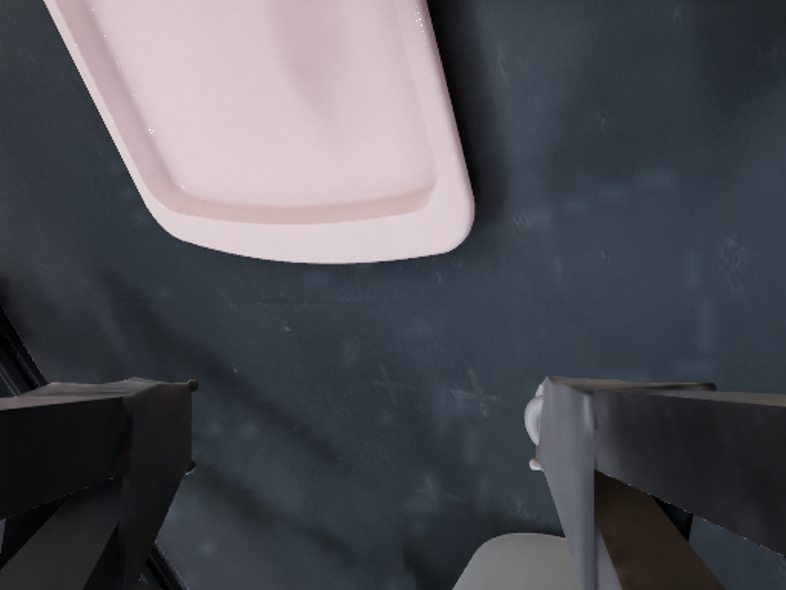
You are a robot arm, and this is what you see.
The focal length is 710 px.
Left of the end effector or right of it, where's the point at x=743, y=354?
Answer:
That's right.
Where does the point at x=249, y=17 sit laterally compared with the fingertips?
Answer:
Something like 3 centimetres to the left.
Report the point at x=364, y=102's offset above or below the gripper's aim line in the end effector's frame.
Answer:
It's 5 centimetres up in the gripper's frame.
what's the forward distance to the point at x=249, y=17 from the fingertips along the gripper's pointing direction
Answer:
Around 10 centimetres forward.
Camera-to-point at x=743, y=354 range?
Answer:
Somewhere near 16 centimetres.
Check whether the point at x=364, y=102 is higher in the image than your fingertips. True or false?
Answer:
True.
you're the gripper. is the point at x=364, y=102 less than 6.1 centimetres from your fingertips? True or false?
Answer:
false
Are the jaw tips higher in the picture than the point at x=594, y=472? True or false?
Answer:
True.
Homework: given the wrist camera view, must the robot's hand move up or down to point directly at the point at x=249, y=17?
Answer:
Move the hand up.
